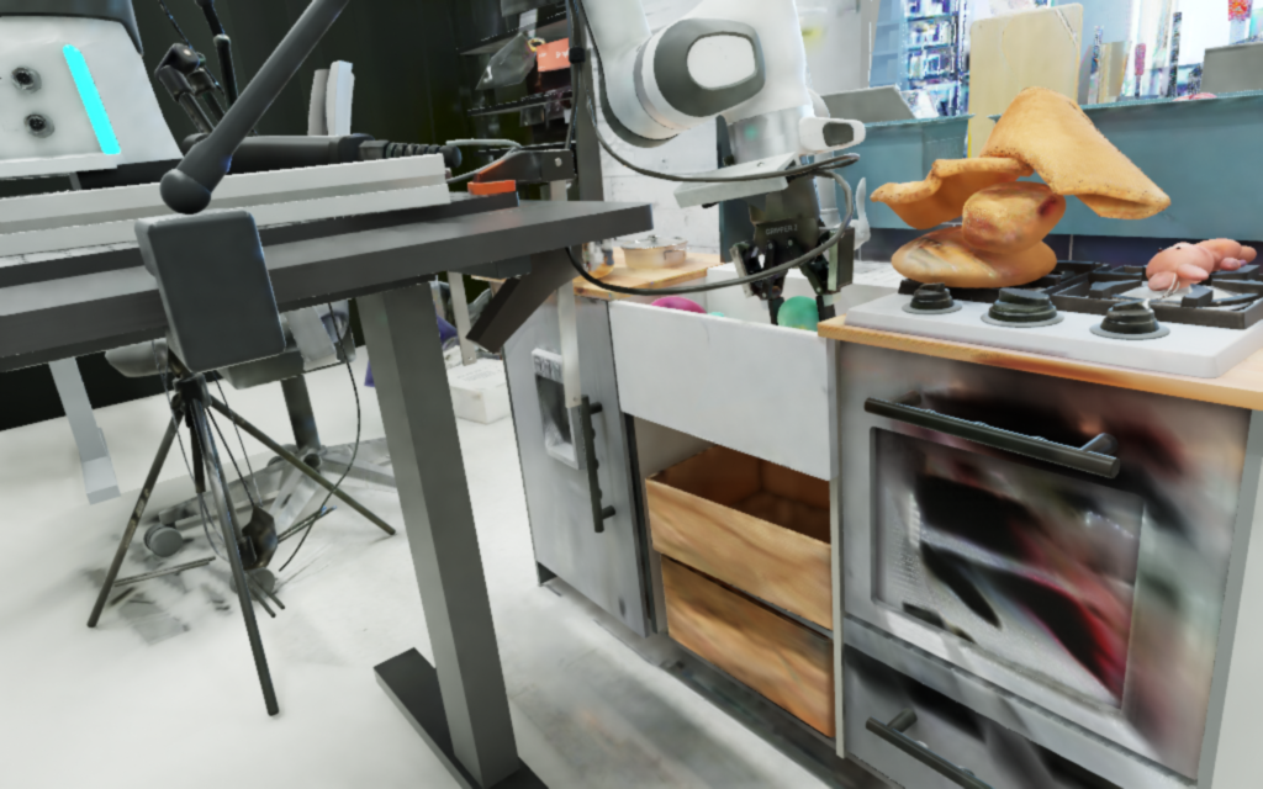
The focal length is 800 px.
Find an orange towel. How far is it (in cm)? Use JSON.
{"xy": [1072, 164], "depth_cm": 60.1}
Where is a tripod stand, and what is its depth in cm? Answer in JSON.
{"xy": [253, 546], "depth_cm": 142.8}
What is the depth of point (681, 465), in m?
1.10
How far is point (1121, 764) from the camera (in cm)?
65.0
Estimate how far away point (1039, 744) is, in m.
0.71
